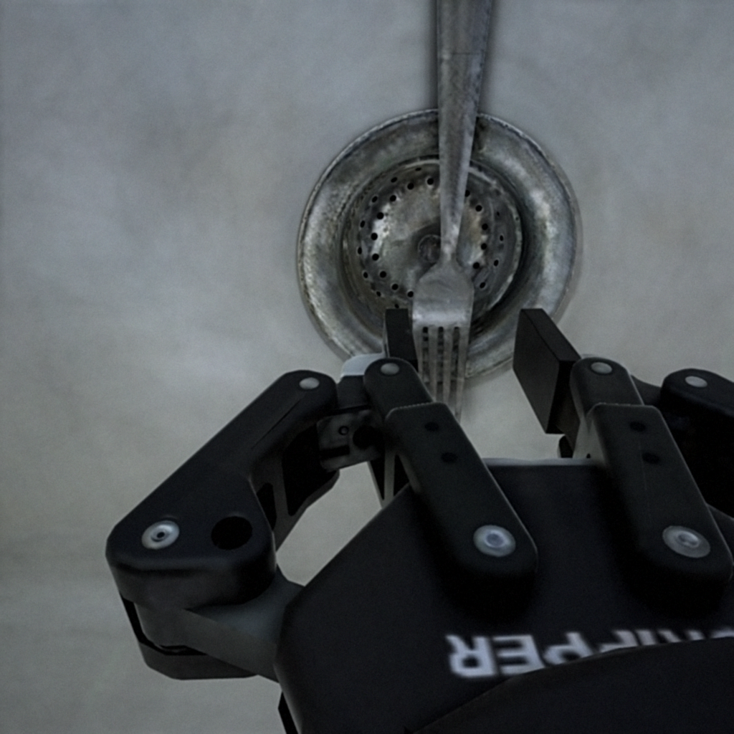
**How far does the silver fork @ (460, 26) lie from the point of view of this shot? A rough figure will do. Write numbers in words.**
Eighteen centimetres

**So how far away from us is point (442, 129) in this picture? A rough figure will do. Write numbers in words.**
Twenty centimetres

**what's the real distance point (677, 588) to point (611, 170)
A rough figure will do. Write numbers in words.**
Eighteen centimetres

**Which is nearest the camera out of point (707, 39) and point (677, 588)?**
Point (677, 588)

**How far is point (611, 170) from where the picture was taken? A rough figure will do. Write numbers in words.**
Twenty-one centimetres

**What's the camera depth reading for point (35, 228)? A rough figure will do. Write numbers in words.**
Twenty-one centimetres

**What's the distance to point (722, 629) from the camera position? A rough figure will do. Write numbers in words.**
Seven centimetres

